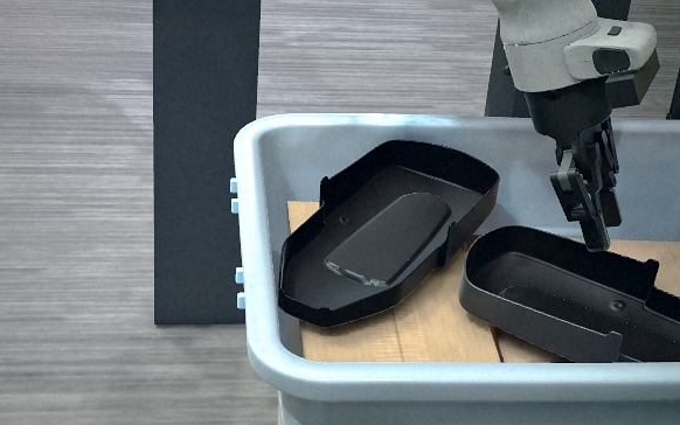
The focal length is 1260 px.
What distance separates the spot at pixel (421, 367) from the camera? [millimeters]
about 1002 millimetres
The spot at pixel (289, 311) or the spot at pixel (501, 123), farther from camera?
the spot at pixel (501, 123)
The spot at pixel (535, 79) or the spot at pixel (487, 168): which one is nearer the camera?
the spot at pixel (535, 79)
